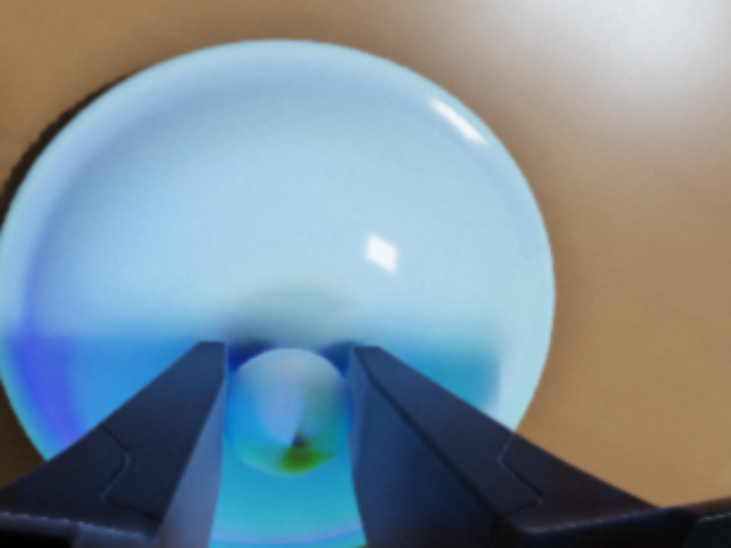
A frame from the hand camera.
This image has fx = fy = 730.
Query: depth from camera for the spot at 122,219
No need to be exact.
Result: 0.10 m
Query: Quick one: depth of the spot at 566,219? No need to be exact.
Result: 0.14 m
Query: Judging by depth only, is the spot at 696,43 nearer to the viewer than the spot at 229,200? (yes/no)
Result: no
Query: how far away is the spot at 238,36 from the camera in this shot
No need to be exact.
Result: 0.12 m
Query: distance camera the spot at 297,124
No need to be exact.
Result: 0.11 m
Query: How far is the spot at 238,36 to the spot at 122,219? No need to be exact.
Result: 0.04 m
